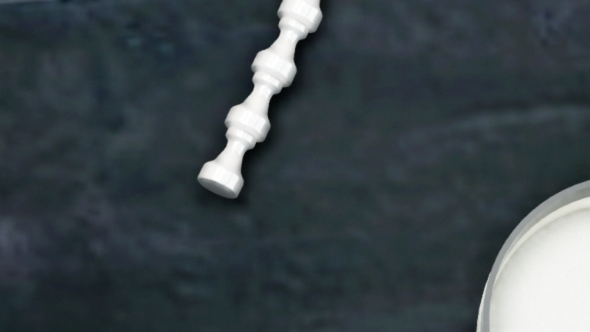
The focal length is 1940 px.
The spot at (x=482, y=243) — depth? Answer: approximately 48.0 cm
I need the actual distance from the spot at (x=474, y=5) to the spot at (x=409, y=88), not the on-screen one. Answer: approximately 2.8 cm
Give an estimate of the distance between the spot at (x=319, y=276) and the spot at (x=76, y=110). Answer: approximately 7.6 cm
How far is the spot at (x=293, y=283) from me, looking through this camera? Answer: approximately 47.8 cm
